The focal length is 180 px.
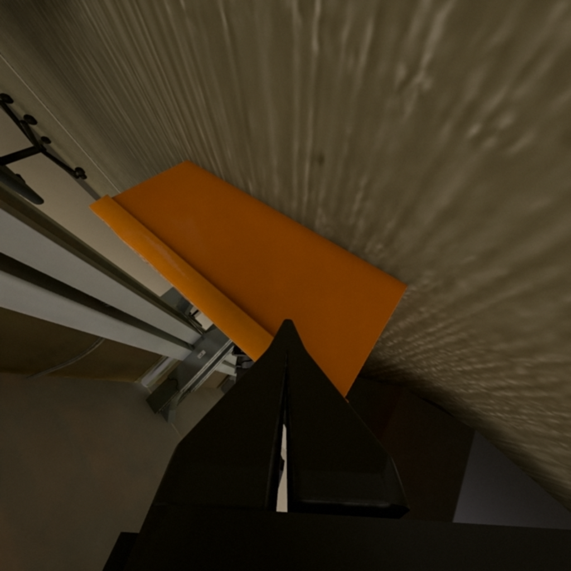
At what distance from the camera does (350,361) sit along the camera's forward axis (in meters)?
0.160

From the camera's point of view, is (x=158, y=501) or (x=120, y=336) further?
(x=120, y=336)

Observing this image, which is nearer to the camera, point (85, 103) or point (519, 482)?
point (519, 482)

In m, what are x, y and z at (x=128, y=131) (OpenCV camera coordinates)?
(-0.349, -0.341, 0.401)

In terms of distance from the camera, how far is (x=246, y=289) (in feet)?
0.638

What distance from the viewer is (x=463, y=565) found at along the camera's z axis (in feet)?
0.083

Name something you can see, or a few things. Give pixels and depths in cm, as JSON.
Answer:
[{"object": "orange box lid", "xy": [139, 235], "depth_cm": 22.7}]

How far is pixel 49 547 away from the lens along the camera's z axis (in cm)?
39.6

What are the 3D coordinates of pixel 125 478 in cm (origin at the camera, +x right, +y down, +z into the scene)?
(-55.4, 66.6, 62.5)

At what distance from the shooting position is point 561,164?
0.290 feet

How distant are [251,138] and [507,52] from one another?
188mm

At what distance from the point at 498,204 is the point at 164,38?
330 millimetres

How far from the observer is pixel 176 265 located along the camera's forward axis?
0.672 ft

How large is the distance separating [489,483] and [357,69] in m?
0.447

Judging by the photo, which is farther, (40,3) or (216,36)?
(40,3)

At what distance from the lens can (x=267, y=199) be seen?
25.2 cm

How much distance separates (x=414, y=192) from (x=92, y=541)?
3.172 feet

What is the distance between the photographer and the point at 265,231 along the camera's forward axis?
0.235m
